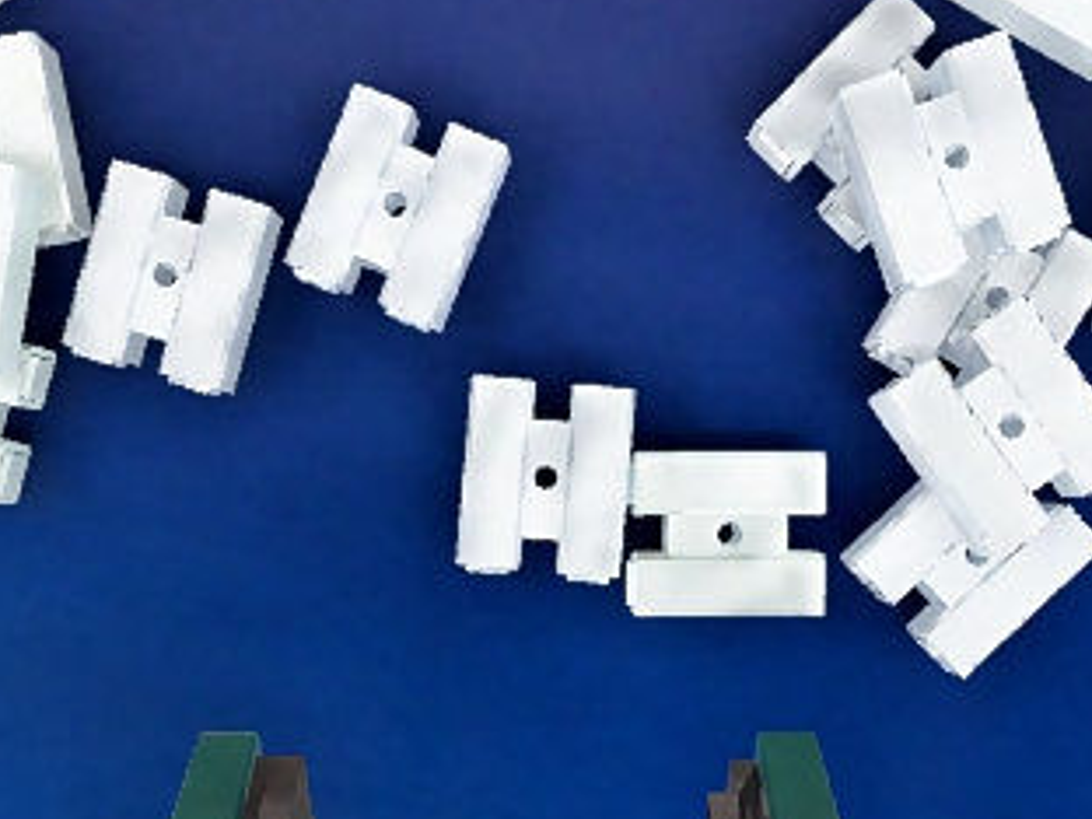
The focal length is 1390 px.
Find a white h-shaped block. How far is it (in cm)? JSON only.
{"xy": [656, 586], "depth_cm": 14.8}
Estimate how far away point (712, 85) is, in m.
0.15
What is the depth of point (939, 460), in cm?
13.9
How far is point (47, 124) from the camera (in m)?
0.15
